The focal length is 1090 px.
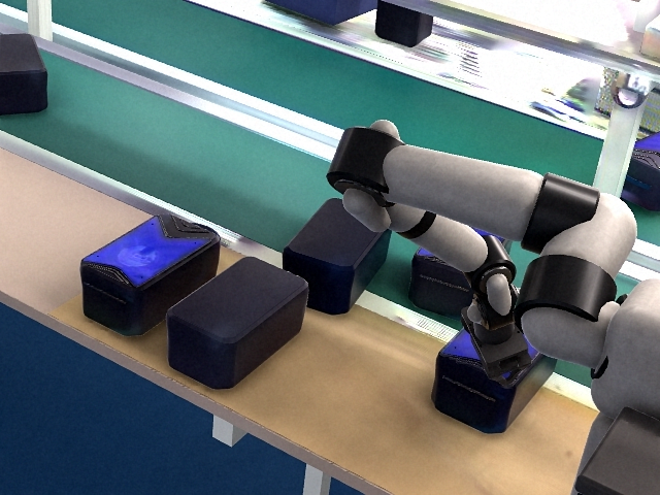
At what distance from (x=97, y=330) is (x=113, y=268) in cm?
11.3

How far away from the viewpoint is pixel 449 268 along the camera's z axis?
1931mm

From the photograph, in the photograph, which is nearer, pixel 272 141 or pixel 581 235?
pixel 581 235

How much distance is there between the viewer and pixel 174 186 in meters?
2.284

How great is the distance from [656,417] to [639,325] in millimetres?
96

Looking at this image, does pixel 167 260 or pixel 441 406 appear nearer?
pixel 441 406

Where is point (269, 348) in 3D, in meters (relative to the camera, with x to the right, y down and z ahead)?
(-0.100, 0.166, 1.806)

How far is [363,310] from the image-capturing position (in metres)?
1.969

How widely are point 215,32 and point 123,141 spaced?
71.3cm

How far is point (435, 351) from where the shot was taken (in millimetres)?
1889

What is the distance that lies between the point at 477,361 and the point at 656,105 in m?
1.245

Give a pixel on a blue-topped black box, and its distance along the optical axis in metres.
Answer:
[135, 302], 1.795 metres

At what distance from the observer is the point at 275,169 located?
7.836 feet

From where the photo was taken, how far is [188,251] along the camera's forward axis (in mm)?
1888

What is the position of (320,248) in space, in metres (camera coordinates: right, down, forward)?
(-0.017, 0.001, 1.942)

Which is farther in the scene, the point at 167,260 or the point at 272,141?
the point at 272,141

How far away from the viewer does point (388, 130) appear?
49.07 inches

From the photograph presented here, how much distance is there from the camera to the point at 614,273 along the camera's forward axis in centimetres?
113.9

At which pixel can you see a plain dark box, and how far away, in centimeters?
[211, 347], 170.4 centimeters
